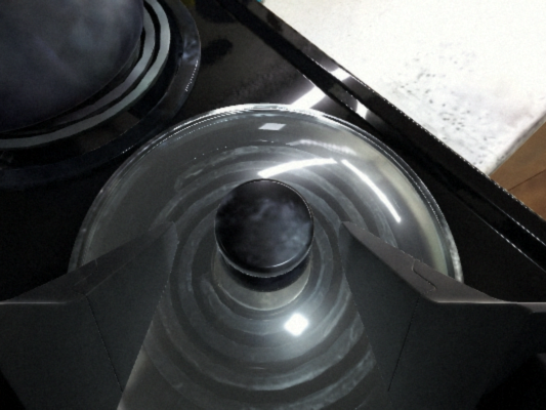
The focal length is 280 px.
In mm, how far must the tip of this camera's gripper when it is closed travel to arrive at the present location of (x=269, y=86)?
145

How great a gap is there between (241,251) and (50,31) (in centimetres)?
15.6

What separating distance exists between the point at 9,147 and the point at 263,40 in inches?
7.87

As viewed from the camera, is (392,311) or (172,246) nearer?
(392,311)

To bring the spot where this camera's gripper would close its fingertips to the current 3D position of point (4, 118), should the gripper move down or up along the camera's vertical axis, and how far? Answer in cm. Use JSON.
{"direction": "up", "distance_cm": 6.3}

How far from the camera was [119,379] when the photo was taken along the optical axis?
0.077m

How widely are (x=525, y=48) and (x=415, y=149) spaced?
24.9 cm

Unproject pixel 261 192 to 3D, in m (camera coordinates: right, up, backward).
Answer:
(-0.005, 0.005, -0.108)

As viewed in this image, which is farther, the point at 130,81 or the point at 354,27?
the point at 354,27

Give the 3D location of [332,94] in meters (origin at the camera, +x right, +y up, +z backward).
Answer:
(0.044, 0.083, -0.215)

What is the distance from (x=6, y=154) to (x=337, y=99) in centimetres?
23.9

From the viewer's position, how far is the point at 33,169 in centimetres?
17.7

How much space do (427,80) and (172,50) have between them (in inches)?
9.82

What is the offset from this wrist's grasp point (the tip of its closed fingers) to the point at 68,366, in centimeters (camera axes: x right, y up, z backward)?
(-3.7, -2.2, 5.8)

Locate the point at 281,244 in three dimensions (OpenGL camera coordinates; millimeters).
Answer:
(3, -14, -100)

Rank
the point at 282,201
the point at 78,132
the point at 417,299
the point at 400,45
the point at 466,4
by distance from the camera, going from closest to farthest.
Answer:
the point at 417,299 < the point at 282,201 < the point at 78,132 < the point at 400,45 < the point at 466,4

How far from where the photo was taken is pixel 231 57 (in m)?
0.229

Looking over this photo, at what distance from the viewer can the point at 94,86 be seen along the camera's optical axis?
0.180m

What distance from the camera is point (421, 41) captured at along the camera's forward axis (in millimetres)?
312

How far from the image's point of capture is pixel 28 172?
0.177 metres

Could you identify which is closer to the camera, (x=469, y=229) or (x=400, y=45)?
(x=469, y=229)

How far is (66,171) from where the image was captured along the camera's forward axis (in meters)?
0.178

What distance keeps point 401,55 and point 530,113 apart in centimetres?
13.2

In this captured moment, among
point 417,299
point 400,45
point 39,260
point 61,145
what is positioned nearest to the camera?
point 417,299

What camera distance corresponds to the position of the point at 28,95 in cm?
15.6

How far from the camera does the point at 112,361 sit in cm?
7.3

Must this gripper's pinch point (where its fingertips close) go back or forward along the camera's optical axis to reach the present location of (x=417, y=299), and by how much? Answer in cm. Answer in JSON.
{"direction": "back", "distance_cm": 4.9}
